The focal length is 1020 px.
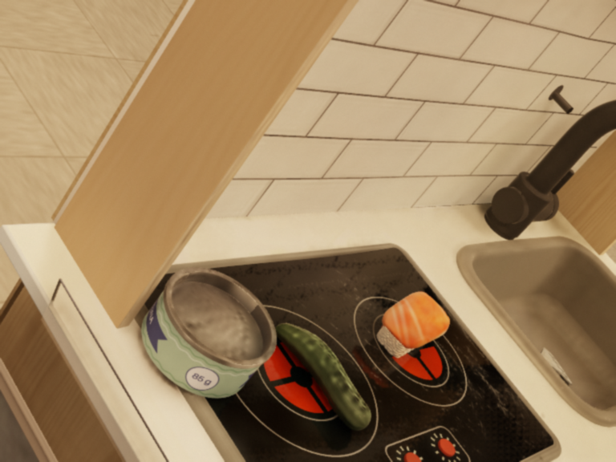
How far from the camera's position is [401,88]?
0.670m

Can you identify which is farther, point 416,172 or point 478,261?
point 478,261

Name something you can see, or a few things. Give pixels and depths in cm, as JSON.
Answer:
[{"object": "green cucumber", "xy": [302, 350], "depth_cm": 58.2}]

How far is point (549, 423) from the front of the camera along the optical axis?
0.712m

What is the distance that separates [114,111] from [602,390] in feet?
4.314

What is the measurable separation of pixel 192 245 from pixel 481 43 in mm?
241

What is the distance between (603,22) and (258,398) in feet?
1.380

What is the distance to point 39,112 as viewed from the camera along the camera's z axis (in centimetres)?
186.9

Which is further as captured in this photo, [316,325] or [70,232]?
[316,325]

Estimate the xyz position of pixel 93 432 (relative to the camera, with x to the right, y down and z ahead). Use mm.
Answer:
(-117, 110, 554)

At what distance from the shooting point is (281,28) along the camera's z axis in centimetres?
44.9

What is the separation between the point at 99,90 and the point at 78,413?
5.115 feet

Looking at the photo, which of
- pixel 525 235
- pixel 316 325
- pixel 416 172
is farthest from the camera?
pixel 525 235

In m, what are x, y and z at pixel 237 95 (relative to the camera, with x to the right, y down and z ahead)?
(-0.033, -0.062, 0.467)

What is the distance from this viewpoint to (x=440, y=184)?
0.833 metres

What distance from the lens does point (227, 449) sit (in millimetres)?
507

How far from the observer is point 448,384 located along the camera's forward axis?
66.6cm

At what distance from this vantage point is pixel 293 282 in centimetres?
64.8
